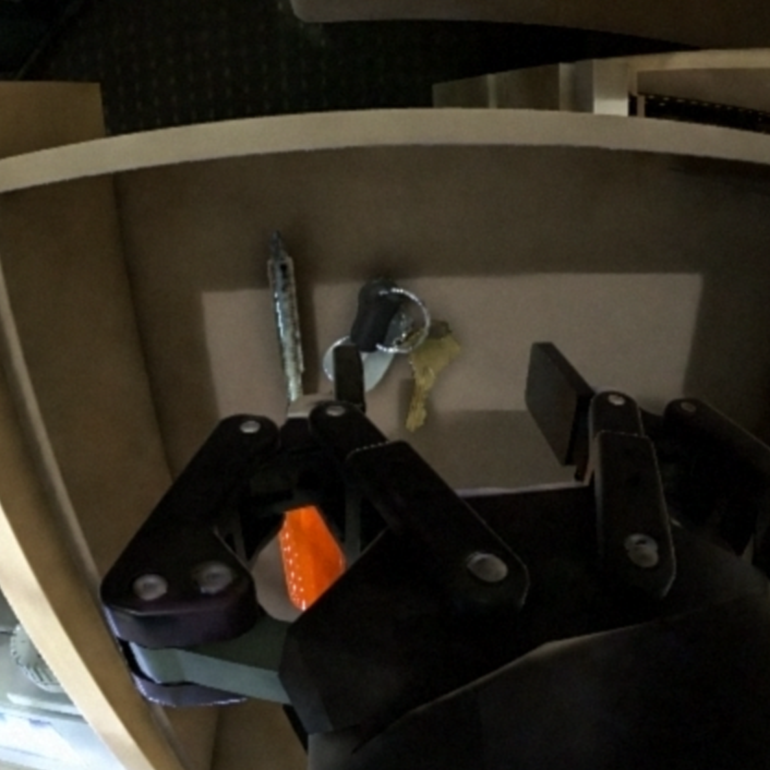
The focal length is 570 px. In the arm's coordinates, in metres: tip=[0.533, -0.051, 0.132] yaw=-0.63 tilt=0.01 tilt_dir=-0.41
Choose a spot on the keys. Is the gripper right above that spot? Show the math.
Keys: at (377, 322)
Where the gripper would land: (413, 298)
Offset right in the image: about -0.016 m
Offset up in the image: about -0.007 m
Image right, in the arm's axes = (cos(yaw), sin(yaw)) = (cos(-0.63), sin(-0.63)) = (0.808, -0.589)
Image up, in the arm's axes = (-sin(yaw), cos(yaw)) = (0.589, 0.808)
Move = offset right * image right + offset up * image up = -0.016 * (0.808, -0.589) + (-0.007) * (0.589, 0.808) = (-0.017, 0.004) m
Goal = tip + move = (0.533, -0.051) + (-0.017, 0.004) = (0.516, -0.047) m
Length of the move = sqrt((-0.017)^2 + 0.004^2) = 0.017 m
Lined up (within 0.02 m)? 0.017 < 0.02, so yes
